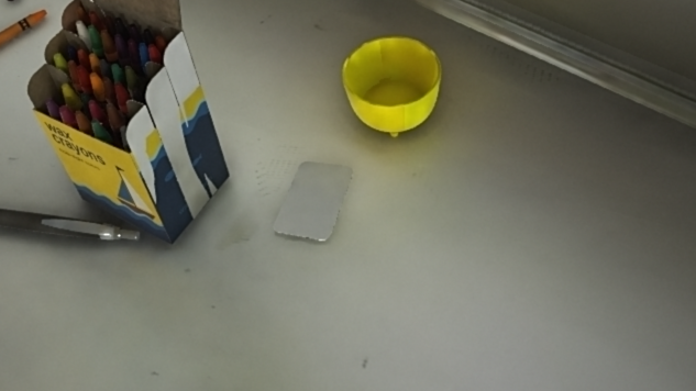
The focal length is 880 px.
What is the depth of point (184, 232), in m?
0.513
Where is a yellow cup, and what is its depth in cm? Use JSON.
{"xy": [377, 70], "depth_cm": 55.1}
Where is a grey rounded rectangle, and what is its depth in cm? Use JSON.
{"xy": [317, 203], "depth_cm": 50.8}
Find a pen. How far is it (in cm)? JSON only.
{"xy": [17, 221], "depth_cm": 52.6}
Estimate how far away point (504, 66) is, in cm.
55.5
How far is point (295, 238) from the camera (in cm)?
49.8
